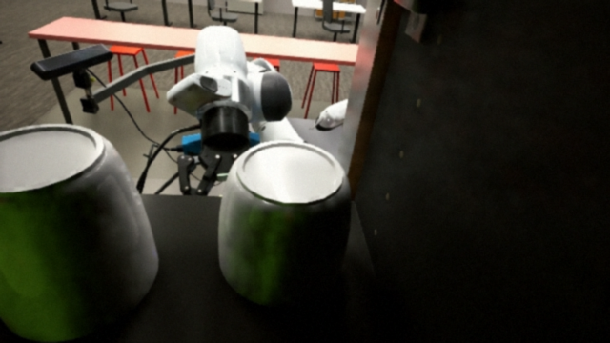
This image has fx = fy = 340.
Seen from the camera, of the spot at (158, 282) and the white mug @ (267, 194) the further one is the spot at (158, 282).
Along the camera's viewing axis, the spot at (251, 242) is 17 centimeters out.
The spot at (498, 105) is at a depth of 12 centimeters.
